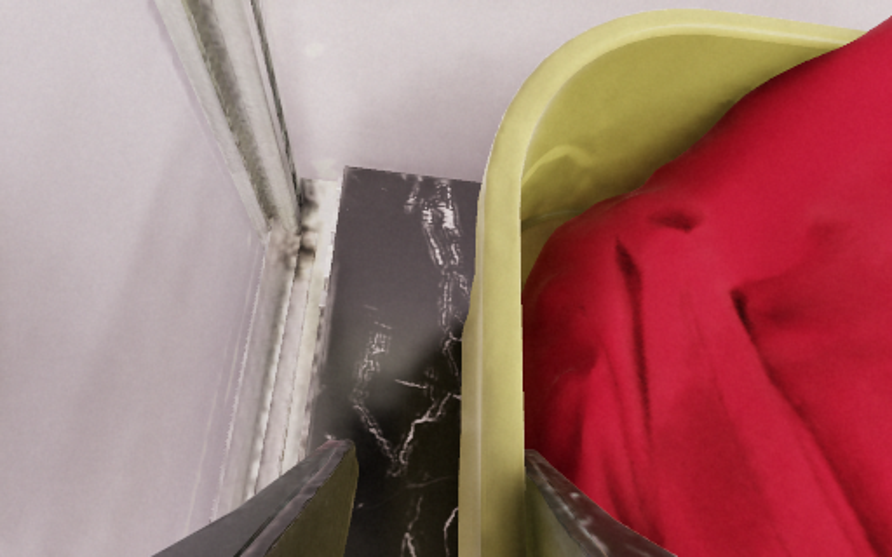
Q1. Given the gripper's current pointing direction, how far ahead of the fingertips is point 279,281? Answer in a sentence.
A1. Measured along the approach axis, the fingertips are short of point 279,281 by 177mm.

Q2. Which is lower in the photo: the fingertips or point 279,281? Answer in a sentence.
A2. The fingertips are lower in the photo.

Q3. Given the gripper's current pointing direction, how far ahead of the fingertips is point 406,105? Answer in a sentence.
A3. Measured along the approach axis, the fingertips are short of point 406,105 by 210mm.

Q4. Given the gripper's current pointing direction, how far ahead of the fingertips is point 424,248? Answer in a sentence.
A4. Measured along the approach axis, the fingertips are short of point 424,248 by 179mm.

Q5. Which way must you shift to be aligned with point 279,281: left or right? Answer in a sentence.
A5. In the photo, point 279,281 is found to the left of the gripper.

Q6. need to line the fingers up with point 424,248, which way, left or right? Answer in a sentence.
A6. From the hand's current position, point 424,248 is to the left.

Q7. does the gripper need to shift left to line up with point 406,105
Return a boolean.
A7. true

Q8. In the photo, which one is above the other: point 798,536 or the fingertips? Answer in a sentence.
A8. The fingertips appear above point 798,536 in the photo.

